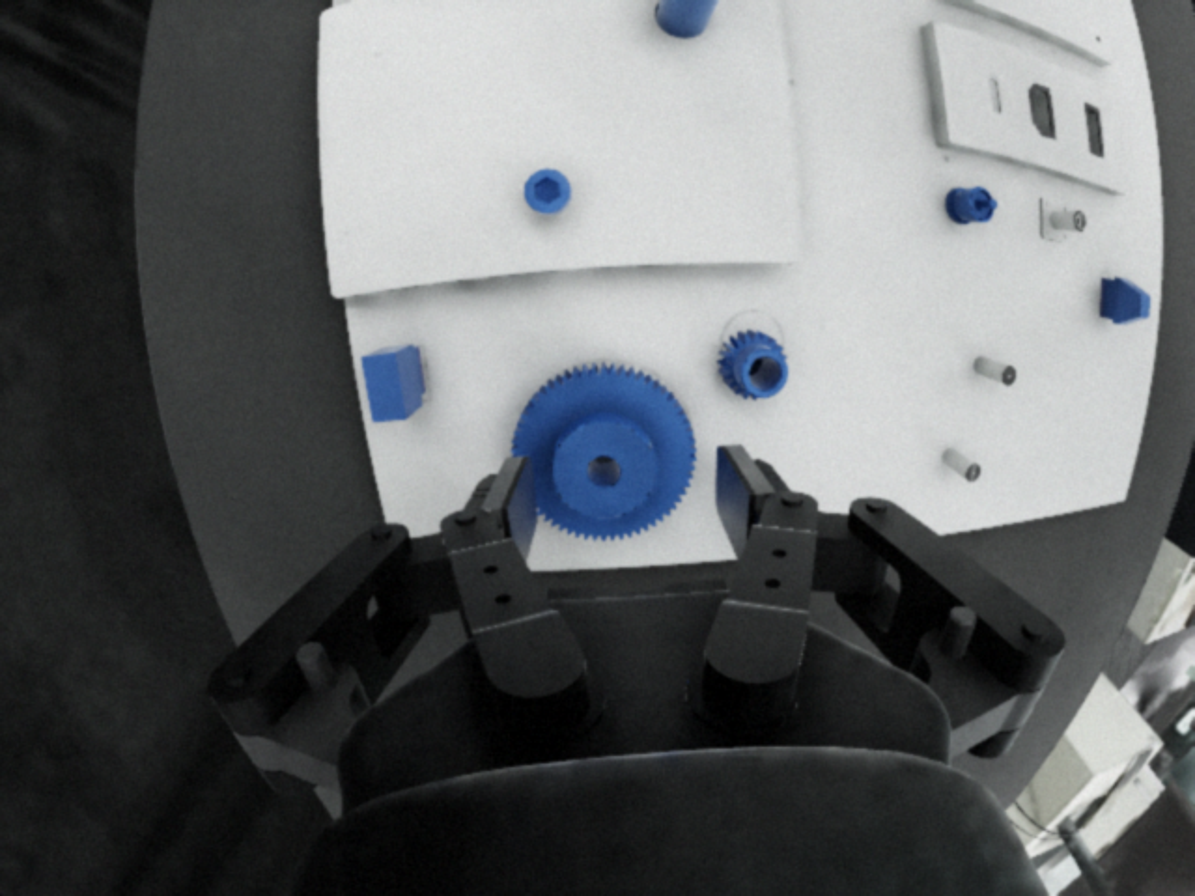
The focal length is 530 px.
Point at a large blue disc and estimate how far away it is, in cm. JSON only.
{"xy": [564, 441], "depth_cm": 16.3}
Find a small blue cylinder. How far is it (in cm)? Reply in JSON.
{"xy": [755, 346], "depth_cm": 15.8}
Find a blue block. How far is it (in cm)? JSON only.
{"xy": [396, 392], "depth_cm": 15.2}
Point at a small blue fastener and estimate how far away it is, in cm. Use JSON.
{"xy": [549, 185], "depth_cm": 13.4}
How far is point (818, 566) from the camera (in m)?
0.107
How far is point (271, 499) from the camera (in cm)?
20.2
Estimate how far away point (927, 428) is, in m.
0.181
